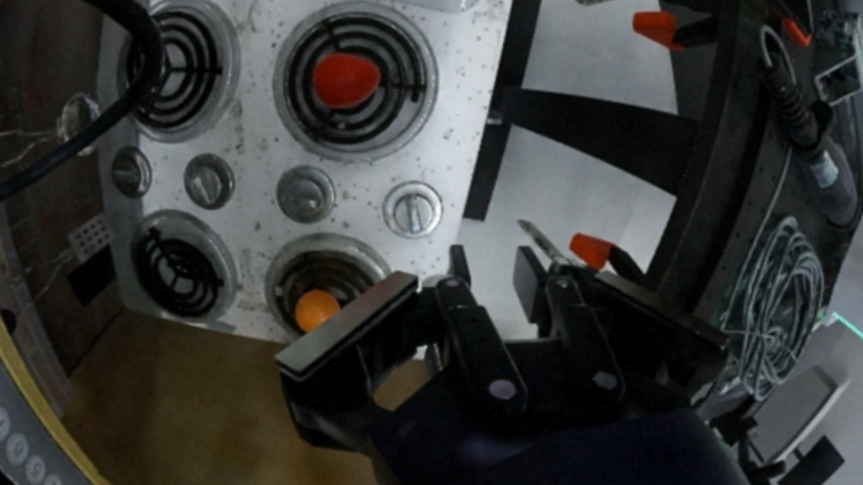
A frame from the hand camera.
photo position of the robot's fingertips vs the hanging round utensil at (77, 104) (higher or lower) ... lower
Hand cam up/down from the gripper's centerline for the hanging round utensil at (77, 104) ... up
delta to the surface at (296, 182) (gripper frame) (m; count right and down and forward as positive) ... (-0.140, -0.015, 0.118)
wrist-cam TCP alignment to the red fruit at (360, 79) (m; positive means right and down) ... (-0.075, -0.093)
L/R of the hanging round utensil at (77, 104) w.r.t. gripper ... left
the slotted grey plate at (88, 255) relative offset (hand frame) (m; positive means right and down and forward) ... (-0.311, 0.015, 0.018)
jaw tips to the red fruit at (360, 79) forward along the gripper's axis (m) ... 0.079
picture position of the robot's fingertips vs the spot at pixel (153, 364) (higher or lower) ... higher
